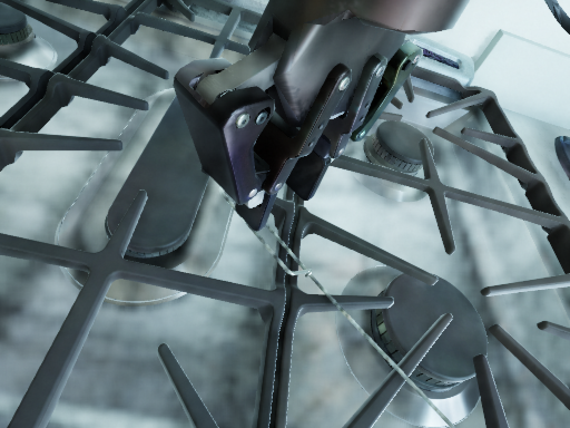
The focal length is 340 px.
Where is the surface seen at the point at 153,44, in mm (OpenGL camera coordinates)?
(-182, 234, -473)

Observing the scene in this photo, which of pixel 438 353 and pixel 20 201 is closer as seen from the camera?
pixel 438 353

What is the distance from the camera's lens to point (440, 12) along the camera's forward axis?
0.103m

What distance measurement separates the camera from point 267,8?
112mm

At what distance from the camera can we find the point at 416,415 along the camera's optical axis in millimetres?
259

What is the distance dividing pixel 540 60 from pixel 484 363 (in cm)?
53.4

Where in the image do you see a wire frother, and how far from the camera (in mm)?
(269, 250), 210 mm

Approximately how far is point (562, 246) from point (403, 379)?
0.839ft

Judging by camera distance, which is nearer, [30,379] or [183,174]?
[30,379]

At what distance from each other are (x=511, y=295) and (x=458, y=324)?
0.119 meters

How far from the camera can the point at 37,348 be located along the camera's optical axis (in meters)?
0.226

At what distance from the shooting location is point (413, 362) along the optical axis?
0.205m

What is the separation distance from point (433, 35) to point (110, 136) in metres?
0.496

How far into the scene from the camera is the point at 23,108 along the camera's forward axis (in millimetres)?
262

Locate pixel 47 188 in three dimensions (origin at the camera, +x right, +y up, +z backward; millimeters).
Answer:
(-209, 22, -300)

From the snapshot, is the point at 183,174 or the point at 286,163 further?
the point at 183,174

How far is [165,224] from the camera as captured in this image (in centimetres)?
26.8

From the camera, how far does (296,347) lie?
27.1 centimetres
